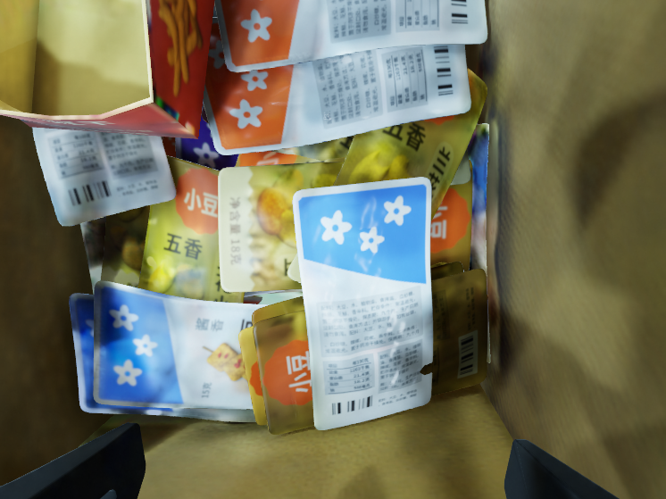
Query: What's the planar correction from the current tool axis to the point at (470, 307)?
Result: right 2.8 inches, then down 1.2 inches
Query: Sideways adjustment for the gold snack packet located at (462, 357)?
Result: right 2.7 inches
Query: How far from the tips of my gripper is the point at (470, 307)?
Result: 6.5 inches
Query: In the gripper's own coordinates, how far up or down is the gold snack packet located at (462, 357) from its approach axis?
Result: down 2.3 inches
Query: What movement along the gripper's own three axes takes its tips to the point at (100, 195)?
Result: left 4.4 inches, then up 1.1 inches, then forward 5.4 inches
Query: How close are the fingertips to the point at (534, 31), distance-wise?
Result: 6.5 inches
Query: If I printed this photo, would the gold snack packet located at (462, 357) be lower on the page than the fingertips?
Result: no
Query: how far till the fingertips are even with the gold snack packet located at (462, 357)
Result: 5.5 inches
